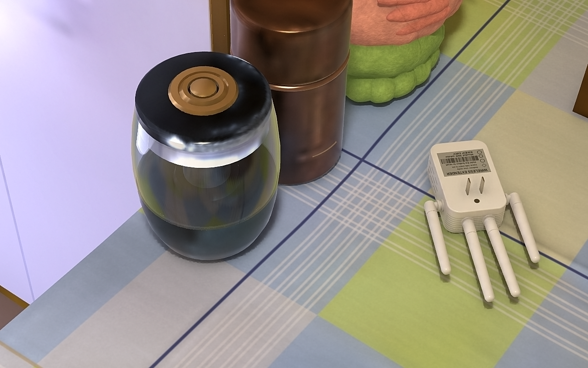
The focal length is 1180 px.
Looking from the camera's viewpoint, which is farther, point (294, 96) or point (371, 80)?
point (371, 80)

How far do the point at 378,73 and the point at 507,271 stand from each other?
9.95 inches

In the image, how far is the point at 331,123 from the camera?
42.79 inches

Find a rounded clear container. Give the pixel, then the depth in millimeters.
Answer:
[182, 185], 970 millimeters

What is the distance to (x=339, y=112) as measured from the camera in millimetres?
1091

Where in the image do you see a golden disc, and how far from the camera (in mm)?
[206, 93], 965 mm

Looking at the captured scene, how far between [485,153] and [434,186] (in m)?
0.058

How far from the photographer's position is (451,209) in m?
1.071

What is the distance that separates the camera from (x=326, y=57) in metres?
1.015

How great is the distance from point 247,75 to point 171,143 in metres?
0.094

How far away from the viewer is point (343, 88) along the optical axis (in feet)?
3.525

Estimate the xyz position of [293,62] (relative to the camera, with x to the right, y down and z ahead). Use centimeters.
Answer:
(-0.1, -10.3, 100.6)

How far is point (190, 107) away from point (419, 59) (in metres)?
0.317

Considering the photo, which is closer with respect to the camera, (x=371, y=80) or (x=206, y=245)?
(x=206, y=245)

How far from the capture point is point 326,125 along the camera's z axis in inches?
42.60

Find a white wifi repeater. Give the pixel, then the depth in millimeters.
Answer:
(472,173), 1100 millimeters

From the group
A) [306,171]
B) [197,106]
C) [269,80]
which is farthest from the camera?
[306,171]

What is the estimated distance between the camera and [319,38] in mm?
993

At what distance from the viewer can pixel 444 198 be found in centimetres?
108.1

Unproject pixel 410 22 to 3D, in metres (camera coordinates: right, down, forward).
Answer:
(0.113, -0.156, 1.147)
